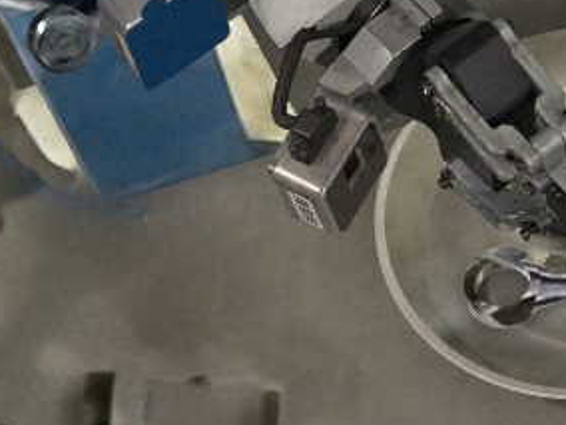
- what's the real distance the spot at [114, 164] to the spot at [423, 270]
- Around 19.2 cm
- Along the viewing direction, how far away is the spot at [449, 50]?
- Around 78.4 cm
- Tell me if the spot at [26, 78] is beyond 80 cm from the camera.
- Yes
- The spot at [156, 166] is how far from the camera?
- Around 121.8 cm
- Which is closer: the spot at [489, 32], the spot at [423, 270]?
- The spot at [489, 32]
